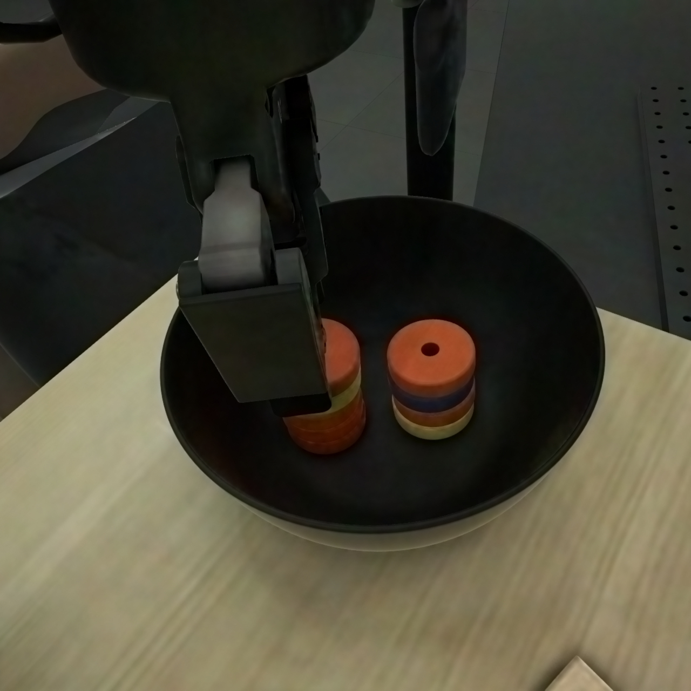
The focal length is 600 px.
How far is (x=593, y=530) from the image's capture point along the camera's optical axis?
240mm

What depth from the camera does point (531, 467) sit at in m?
0.232

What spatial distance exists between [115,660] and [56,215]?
1.409 ft

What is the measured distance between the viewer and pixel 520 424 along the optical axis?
0.860 feet

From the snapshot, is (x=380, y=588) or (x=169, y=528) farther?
(x=169, y=528)

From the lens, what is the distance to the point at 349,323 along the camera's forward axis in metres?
0.316

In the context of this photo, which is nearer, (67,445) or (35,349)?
(67,445)

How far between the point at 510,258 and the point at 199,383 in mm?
150

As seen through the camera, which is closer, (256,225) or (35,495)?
(256,225)

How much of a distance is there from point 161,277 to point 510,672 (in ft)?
1.516

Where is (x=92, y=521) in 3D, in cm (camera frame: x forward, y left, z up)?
(26.6, 11.2, -7.8)

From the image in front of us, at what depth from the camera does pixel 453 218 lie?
285 millimetres

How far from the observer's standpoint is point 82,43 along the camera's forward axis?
0.125 metres

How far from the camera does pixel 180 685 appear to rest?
219 mm

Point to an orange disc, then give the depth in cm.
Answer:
(448, 367), 24.2 cm

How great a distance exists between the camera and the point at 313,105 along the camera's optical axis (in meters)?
0.183

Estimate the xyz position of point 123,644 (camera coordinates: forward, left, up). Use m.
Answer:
(0.230, 0.085, -0.115)

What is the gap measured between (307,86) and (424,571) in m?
0.181
